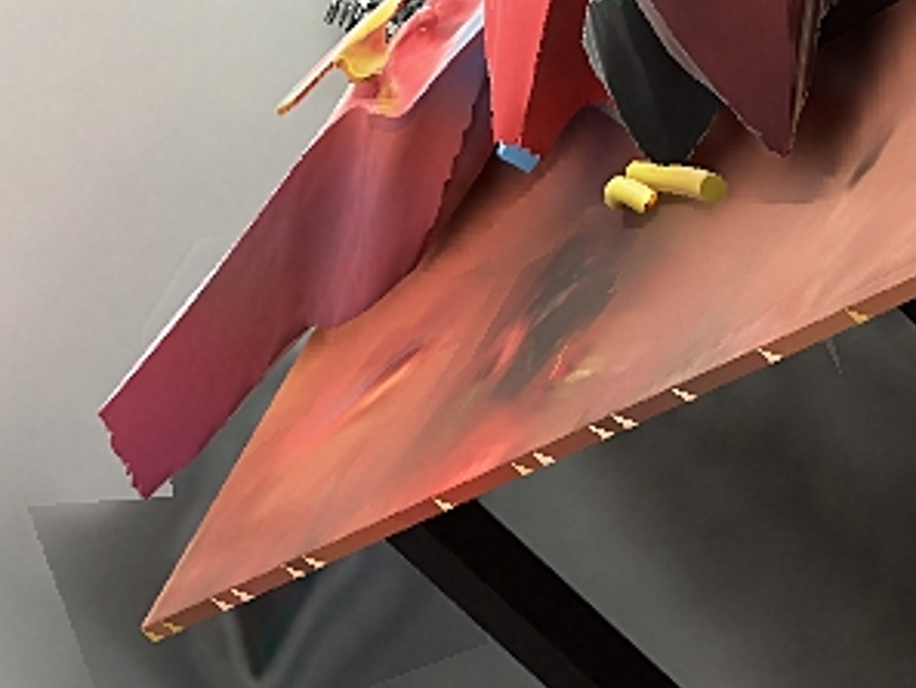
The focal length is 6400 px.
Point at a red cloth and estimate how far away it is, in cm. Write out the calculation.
Pixel: (155, 421)
Opposite edges: (272, 197), (389, 289)
Size in pixels = √((389 - 272)² + (289 - 197)²) = 149 px
Real size ≈ 8.8 cm
Depth = focal length · real size / size in pixels = 6400 · 8.8 / 149 = 378.0 cm
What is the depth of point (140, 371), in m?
3.798
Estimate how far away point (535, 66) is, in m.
3.562
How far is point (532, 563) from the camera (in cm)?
371.8
